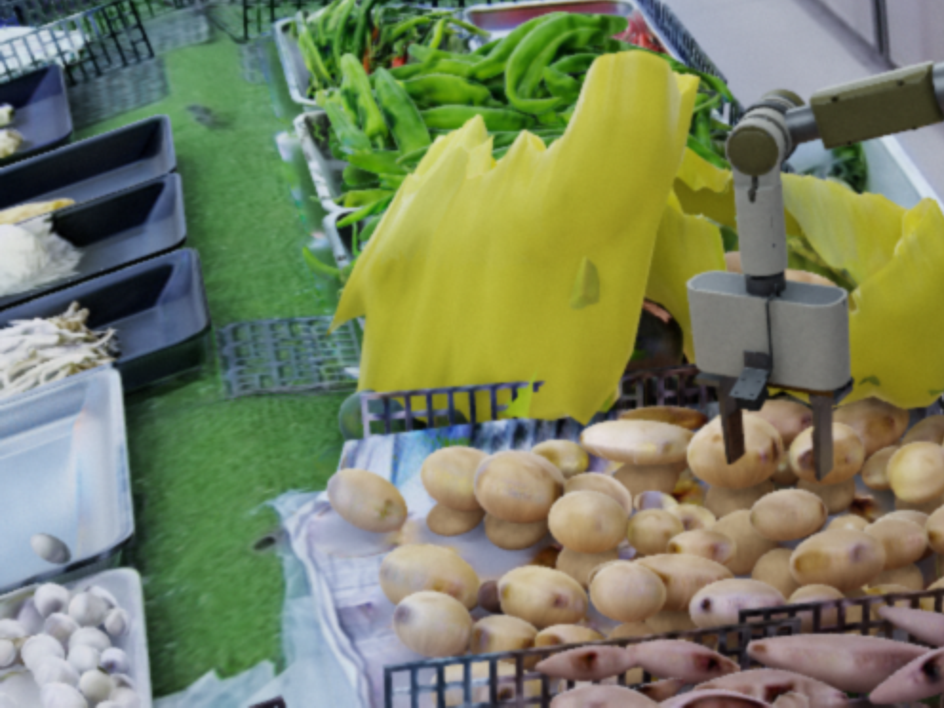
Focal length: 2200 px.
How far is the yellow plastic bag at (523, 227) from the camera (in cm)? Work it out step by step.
Physical size ≈ 28.0 cm
Opposite edges: (396, 194), (650, 260)
Apparent size = √((650 - 396)² + (260 - 194)²) = 262 px
Depth = focal length · physical size / apparent size = 2200 · 28.0 / 262 = 235.1 cm
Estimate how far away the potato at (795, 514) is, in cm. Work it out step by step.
Physical size ≈ 7.4 cm
Opposite edges: (749, 514), (825, 514)
Apparent size = 825 - 749 = 76 px
Depth = focal length · physical size / apparent size = 2200 · 7.4 / 76 = 214.2 cm
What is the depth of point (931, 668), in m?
1.77
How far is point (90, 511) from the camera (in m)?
2.30
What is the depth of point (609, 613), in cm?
191.5
